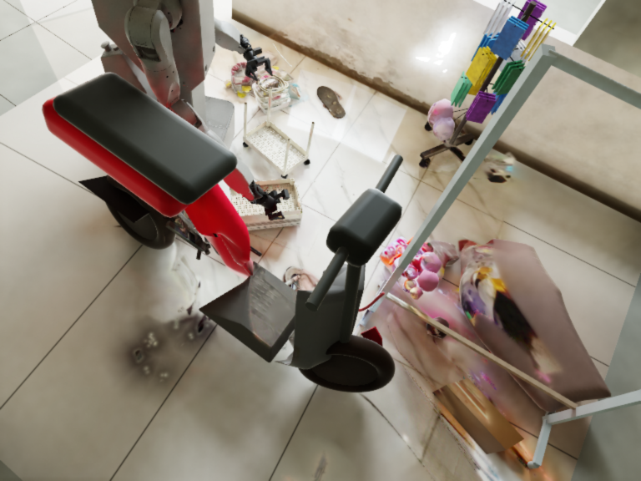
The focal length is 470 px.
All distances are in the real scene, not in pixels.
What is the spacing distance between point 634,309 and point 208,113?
241.7cm

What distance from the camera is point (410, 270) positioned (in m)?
2.042

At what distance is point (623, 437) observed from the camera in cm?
210.6

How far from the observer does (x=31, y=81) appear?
8.441 ft

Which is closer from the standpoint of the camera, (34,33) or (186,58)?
(186,58)

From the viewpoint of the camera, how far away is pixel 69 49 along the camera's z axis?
8.955ft

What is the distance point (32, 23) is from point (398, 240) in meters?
2.502

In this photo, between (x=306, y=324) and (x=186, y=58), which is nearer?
(x=306, y=324)

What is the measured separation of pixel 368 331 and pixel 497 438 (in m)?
0.664

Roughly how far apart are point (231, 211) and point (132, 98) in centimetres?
52.0

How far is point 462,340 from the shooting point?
6.338 ft

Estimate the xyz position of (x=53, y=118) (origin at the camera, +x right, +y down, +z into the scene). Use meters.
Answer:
(-0.939, -0.428, 1.656)

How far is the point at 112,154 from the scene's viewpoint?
160.2 cm

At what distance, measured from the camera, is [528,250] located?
239.3 centimetres

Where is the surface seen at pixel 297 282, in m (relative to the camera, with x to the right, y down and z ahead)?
(-0.108, 0.199, 2.217)

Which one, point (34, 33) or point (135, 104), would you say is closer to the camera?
point (135, 104)

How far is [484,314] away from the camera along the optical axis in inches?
85.58
